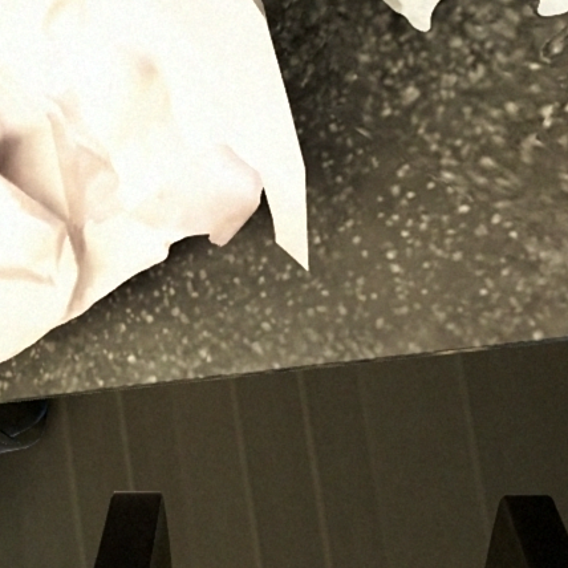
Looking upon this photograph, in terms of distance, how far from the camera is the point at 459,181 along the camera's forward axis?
18.9 cm

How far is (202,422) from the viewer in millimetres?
1171

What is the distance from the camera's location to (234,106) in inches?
6.16

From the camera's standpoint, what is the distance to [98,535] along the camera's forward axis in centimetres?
123.9

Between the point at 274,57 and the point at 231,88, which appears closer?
the point at 274,57

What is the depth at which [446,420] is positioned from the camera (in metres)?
1.050

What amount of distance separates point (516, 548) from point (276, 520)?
1.085 meters

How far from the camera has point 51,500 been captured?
4.156 feet

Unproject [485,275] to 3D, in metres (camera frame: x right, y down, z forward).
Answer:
(0.050, -0.002, 0.188)

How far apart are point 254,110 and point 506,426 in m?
0.953

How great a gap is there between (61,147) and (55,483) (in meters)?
1.159

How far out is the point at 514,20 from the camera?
182mm

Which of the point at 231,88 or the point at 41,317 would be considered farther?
the point at 41,317

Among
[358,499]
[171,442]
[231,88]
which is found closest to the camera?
[231,88]

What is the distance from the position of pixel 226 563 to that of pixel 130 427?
25.2 cm

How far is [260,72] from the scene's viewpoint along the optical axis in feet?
0.449

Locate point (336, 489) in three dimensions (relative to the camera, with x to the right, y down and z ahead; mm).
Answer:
(75, 293, 1106)
